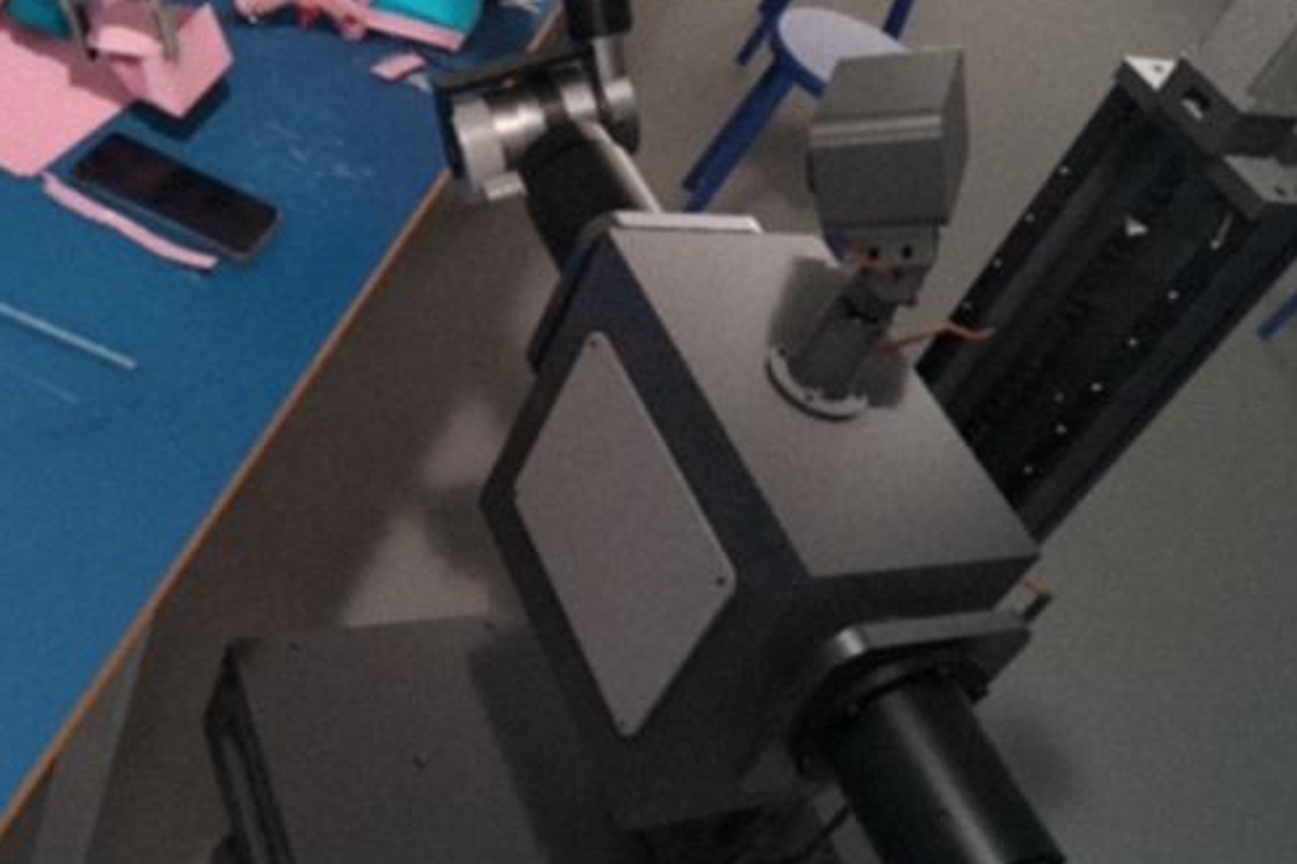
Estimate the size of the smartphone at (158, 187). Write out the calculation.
True span ≈ 16.3 cm
Edge pixels: (87, 153), (266, 239)
Apparent span = √((266 - 87)² + (239 - 153)²) = 199 px
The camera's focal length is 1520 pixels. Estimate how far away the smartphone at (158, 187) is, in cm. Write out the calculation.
Depth = focal length × true span / apparent span = 1520 × 16.3 / 199 = 124.5 cm
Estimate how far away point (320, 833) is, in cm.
130.8
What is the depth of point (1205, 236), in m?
0.94
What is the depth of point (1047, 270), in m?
1.05
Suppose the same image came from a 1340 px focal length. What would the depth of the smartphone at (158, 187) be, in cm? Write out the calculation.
Depth = focal length × true span / apparent span = 1340 × 16.3 / 199 = 109.8 cm
